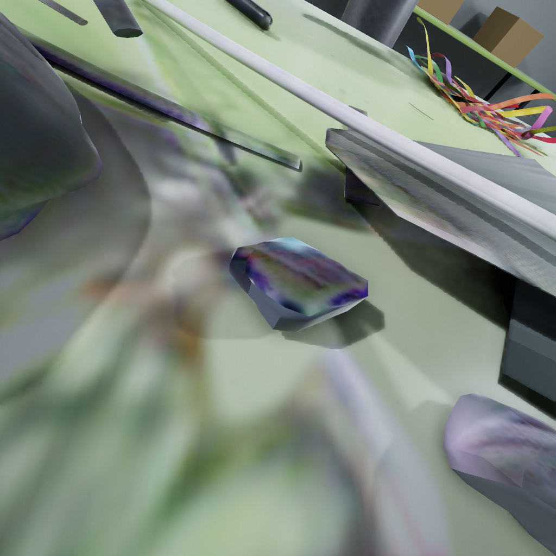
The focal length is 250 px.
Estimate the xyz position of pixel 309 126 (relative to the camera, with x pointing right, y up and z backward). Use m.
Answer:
(0.020, 0.095, -0.156)

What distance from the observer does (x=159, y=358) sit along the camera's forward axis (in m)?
0.060

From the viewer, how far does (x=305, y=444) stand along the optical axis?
61 mm

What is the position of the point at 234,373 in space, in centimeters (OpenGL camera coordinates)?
(-1.1, -2.5, -6.4)

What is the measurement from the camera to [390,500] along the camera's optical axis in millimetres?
62

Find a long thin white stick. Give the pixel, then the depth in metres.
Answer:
(442,166), 0.094 metres

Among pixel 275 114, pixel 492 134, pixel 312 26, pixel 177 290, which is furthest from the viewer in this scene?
pixel 492 134

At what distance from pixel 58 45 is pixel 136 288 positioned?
12.8cm

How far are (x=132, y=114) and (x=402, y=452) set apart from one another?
0.154m

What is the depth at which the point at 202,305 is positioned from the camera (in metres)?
0.071

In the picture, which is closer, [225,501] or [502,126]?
[225,501]

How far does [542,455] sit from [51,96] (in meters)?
0.157

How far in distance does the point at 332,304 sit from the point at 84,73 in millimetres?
136

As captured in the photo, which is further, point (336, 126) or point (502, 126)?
point (502, 126)

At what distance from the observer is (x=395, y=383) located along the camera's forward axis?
0.080m

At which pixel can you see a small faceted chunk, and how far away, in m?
(285,293), 0.065 m

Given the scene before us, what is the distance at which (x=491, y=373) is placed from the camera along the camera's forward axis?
0.320 ft

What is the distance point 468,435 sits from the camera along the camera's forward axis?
0.218ft

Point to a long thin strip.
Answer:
[113,80]

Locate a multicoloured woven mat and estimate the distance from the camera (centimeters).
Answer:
[465,106], 35.4 centimeters

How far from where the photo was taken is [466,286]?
0.404ft
